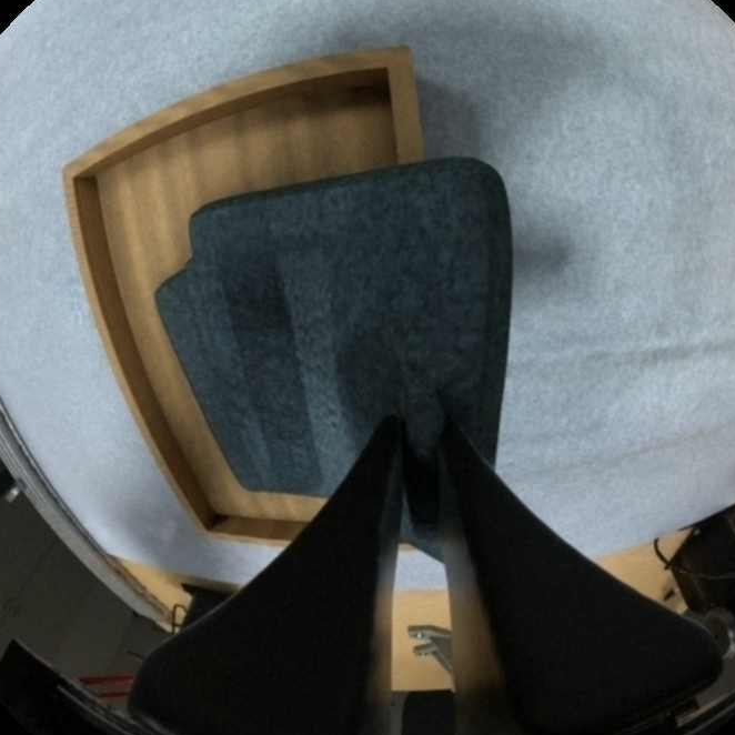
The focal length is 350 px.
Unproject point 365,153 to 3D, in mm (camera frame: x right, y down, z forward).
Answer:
(-1, -79, 110)

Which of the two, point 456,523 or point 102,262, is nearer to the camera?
point 456,523

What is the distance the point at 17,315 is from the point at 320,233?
0.271 meters

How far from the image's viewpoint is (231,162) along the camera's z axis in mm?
114

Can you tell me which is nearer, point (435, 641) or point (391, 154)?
point (391, 154)

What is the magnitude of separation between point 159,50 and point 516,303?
0.701 feet

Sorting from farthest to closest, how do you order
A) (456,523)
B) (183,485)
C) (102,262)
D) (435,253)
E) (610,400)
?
1. (183,485)
2. (610,400)
3. (102,262)
4. (435,253)
5. (456,523)

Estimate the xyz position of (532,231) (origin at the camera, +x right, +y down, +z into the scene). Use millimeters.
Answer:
(69, -57, 126)

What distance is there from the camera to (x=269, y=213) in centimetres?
10.6

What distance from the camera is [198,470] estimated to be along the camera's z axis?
0.640ft

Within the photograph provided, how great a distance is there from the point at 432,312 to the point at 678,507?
31.9cm

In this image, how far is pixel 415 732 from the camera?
87.0 cm

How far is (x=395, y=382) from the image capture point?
8.2 cm

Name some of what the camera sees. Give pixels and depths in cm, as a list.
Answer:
- folded dark green towel (299, 401): 14.3 cm
- wooden tray wall (285, 77): 8.4 cm

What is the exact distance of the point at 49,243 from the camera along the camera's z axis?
0.142 meters

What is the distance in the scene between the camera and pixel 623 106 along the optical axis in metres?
0.091

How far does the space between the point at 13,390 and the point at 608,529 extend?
54.8 centimetres

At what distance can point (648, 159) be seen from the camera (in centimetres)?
10.0
